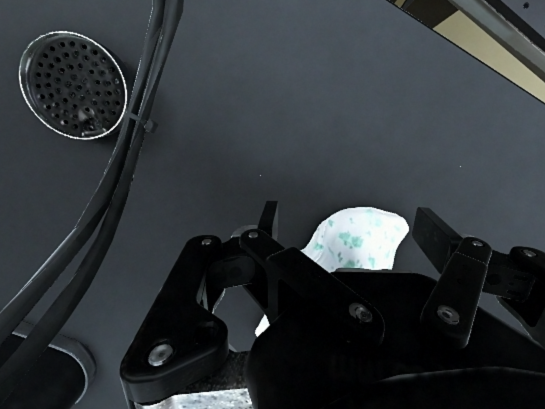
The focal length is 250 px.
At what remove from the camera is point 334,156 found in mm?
262

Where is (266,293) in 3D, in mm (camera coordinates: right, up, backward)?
(0, -37, -114)

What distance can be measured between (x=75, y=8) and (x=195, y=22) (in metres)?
0.111

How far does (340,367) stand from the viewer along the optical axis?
6.3 cm

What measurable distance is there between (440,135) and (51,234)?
0.451m

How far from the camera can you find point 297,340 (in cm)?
7.0

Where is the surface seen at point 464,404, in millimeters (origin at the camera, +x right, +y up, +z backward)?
(25, -25, -31)

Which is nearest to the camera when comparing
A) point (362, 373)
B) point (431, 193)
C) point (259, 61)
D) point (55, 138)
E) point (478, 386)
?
point (478, 386)

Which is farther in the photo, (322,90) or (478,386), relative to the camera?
(322,90)

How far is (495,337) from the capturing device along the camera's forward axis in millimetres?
66

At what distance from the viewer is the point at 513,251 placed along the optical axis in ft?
0.317

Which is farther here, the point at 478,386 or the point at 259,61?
the point at 259,61

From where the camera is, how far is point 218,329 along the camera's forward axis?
0.072 meters

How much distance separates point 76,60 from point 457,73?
0.355m

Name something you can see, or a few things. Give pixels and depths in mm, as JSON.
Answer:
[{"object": "black round perforated dish", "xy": [85, 94], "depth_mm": 240}]

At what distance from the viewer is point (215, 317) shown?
2.98 inches

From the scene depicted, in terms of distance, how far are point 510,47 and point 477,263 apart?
30.6 centimetres

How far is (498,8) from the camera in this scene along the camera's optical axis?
19.5 centimetres
